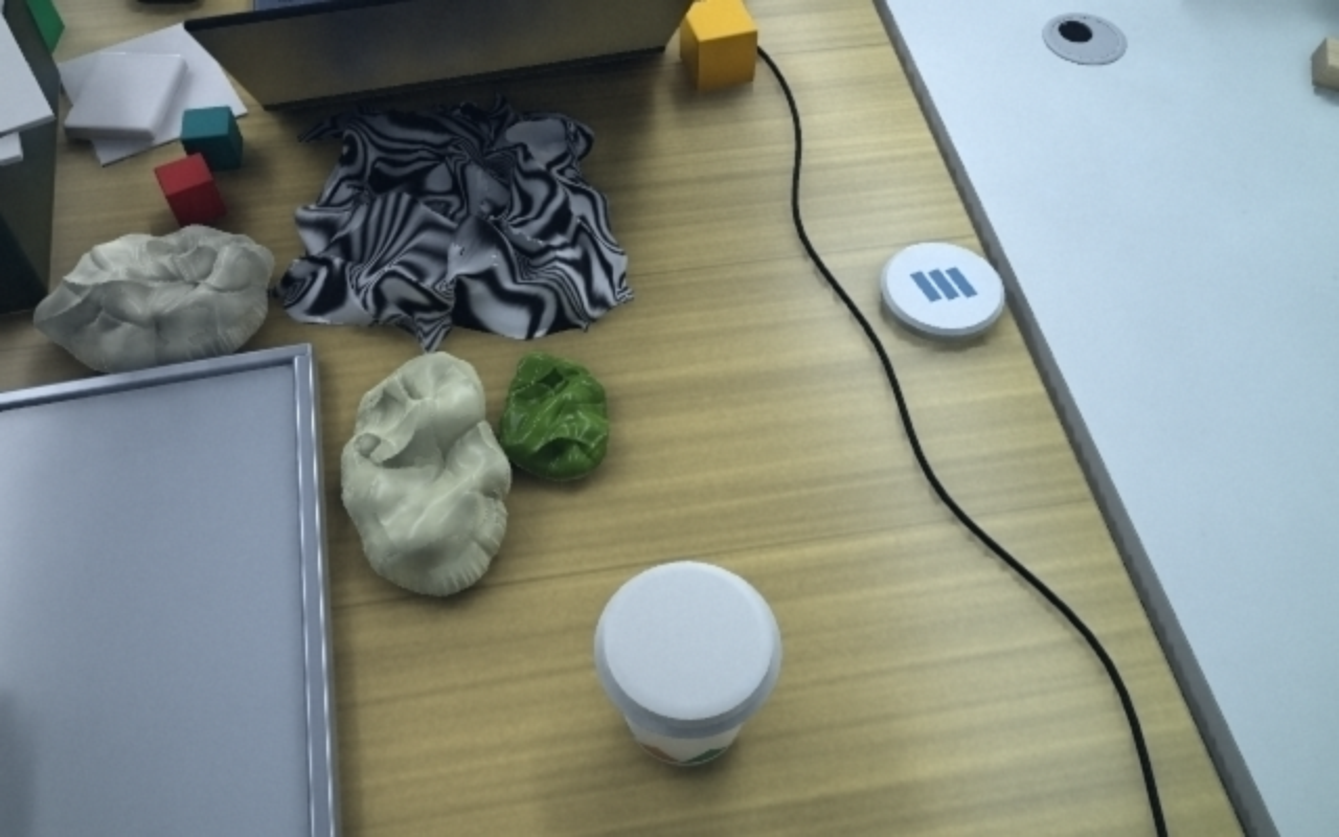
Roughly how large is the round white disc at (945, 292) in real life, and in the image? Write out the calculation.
Real span ≈ 7.3 cm
Opposite edges: (881, 292), (1003, 292)
Span in pixels = 1003 − 881 = 122 px
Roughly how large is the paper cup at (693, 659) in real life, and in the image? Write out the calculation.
Real span ≈ 7.7 cm
Opposite edges: (640, 573), (738, 730)
Span in pixels = √((738 − 640)² + (730 − 573)²) = 185 px
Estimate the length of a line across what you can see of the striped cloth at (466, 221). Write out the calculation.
Real span ≈ 19.2 cm
Opposite edges: (301, 239), (608, 207)
Span in pixels = √((608 − 301)² + (239 − 207)²) = 309 px
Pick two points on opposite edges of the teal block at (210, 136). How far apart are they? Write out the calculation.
Real span ≈ 4.1 cm
Opposite edges: (208, 107), (214, 171)
Span in pixels = √((214 − 208)² + (171 − 107)²) = 64 px
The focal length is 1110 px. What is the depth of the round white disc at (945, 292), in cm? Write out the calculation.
Distance from the camera = focal length × real span / span in pixels = 1110 × 7.3 / 122 = 66.4 cm
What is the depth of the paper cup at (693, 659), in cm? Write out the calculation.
Distance from the camera = focal length × real span / span in pixels = 1110 × 7.7 / 185 = 46.2 cm
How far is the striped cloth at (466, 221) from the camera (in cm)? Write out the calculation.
Distance from the camera = focal length × real span / span in pixels = 1110 × 19.2 / 309 = 69.0 cm
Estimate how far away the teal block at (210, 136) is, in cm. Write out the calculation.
Distance from the camera = focal length × real span / span in pixels = 1110 × 4.1 / 64 = 71.1 cm
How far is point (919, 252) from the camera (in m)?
0.678
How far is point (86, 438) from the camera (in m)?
0.595
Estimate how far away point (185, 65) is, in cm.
77.5
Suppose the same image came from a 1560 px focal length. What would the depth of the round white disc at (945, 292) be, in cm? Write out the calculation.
Distance from the camera = focal length × real span / span in pixels = 1560 × 7.3 / 122 = 93.3 cm
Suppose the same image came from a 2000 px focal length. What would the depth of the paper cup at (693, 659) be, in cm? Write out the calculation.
Distance from the camera = focal length × real span / span in pixels = 2000 × 7.7 / 185 = 83.2 cm
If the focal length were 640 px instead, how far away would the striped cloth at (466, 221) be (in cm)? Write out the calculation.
Distance from the camera = focal length × real span / span in pixels = 640 × 19.2 / 309 = 39.8 cm
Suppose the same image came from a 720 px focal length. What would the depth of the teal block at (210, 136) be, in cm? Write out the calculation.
Distance from the camera = focal length × real span / span in pixels = 720 × 4.1 / 64 = 46.1 cm
